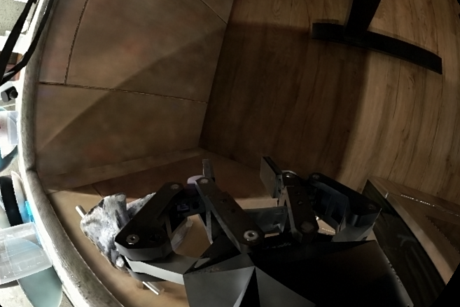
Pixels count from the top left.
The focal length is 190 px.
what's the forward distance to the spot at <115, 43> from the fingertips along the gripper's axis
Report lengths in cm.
about 31.5 centimetres
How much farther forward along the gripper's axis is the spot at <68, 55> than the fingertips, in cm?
about 21.5 centimetres
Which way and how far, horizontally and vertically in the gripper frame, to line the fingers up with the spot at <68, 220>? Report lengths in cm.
27.7 centimetres to the left and 14.0 centimetres down
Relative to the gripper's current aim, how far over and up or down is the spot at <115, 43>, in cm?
25.3 centimetres to the left and 19.3 centimetres up
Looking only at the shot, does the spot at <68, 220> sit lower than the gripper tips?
yes
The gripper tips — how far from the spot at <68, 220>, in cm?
about 31.6 centimetres
